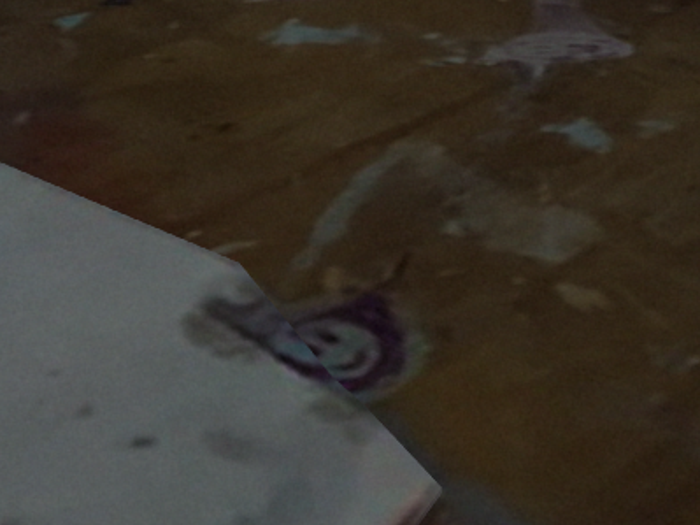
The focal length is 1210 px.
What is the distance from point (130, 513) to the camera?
119 mm

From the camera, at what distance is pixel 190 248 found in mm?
159

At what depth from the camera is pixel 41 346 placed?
141 millimetres

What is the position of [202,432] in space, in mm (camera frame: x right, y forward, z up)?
(-16, 129, -18)

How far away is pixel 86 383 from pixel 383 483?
36 mm

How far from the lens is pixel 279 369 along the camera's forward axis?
0.455 feet

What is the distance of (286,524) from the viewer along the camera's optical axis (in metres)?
0.119

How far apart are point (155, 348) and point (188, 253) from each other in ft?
0.067

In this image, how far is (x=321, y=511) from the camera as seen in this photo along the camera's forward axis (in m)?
0.120

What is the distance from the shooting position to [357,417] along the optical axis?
13.2 cm

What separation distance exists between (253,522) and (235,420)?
1.5 centimetres

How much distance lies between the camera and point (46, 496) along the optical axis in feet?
0.397

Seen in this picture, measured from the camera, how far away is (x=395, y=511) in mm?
121

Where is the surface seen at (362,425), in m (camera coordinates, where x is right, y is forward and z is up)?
(0.001, 0.131, -0.018)

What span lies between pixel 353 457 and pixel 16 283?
5.2 cm

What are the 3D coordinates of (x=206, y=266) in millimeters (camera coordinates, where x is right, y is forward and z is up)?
(-19, 156, 0)

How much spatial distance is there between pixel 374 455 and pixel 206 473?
0.058 ft
